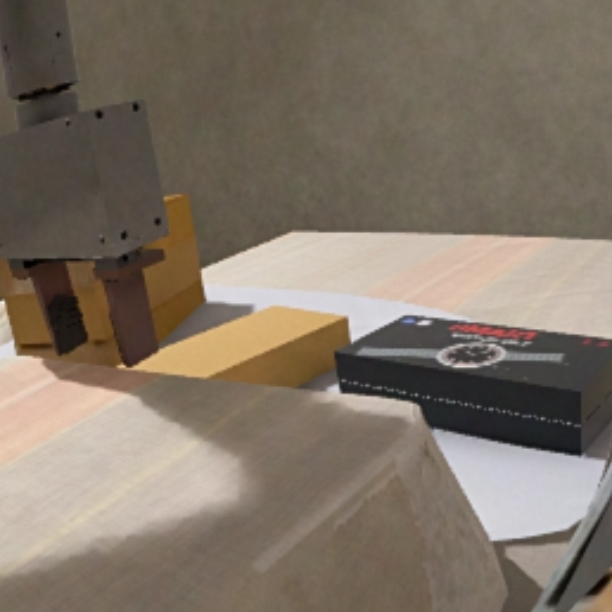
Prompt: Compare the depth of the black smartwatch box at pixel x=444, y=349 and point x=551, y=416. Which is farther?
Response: black smartwatch box at pixel x=444, y=349

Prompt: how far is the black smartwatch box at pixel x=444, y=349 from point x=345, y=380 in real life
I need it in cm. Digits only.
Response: 7.9

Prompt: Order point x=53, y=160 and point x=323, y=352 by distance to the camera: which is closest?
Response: point x=53, y=160

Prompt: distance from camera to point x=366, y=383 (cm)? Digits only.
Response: 48.7

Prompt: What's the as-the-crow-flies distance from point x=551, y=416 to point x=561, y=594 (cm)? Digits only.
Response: 22.5

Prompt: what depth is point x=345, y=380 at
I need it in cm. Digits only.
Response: 50.1

